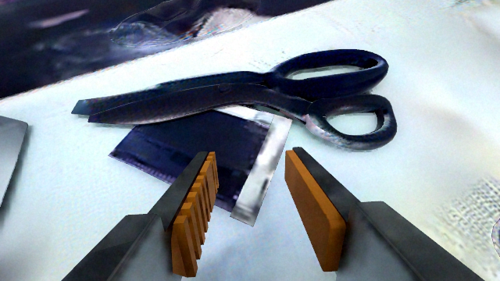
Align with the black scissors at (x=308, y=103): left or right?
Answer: right
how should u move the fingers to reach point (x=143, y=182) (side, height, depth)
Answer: 6.8 cm left, 2.6 cm down, 2.9 cm forward
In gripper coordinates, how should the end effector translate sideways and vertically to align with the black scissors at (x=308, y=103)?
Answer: 4.3 cm right, 2.0 cm up
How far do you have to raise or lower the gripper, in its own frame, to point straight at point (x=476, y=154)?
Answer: 1.1 cm down
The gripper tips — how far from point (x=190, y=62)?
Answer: 13.4 cm
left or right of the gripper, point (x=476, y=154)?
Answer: right
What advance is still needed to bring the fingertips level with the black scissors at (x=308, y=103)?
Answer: 5.7 cm
